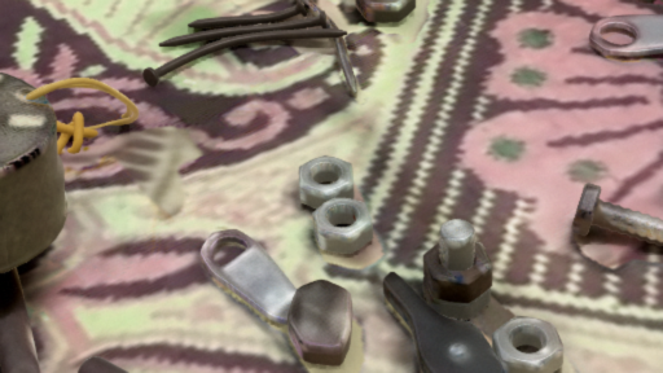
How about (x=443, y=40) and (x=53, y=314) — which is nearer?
(x=53, y=314)

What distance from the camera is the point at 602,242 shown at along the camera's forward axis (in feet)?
1.19

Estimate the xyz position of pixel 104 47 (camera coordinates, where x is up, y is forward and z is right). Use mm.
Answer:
(35, 421, -58)

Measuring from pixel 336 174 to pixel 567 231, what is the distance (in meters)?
0.05

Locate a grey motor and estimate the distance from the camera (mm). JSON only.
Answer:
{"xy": [44, 198], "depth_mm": 333}

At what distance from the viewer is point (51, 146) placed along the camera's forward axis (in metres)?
0.33

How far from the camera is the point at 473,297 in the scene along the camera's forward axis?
34.0 cm

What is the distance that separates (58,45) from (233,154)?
0.07m

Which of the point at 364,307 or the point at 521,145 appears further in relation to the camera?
the point at 521,145

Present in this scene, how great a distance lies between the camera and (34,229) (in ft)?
1.09

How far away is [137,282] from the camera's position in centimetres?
35.7

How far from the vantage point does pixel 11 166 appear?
0.32 m

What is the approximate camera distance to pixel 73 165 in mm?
387

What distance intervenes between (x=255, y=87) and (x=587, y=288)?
0.10 m

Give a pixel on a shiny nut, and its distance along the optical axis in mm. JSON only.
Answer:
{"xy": [514, 329], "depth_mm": 334}

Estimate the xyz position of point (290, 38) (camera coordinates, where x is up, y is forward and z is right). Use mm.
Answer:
(37, 418, -10)

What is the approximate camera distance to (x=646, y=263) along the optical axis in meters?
0.36

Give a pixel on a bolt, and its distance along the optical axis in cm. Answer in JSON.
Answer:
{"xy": [626, 223], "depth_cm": 35.6}

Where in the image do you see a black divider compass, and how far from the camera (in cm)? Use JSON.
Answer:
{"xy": [434, 347], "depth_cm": 33.2}

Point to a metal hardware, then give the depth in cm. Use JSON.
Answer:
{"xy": [316, 312], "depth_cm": 34.0}

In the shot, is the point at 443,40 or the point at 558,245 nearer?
the point at 558,245

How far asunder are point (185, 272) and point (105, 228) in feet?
0.08

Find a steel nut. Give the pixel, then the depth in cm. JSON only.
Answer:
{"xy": [320, 169], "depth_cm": 37.5}
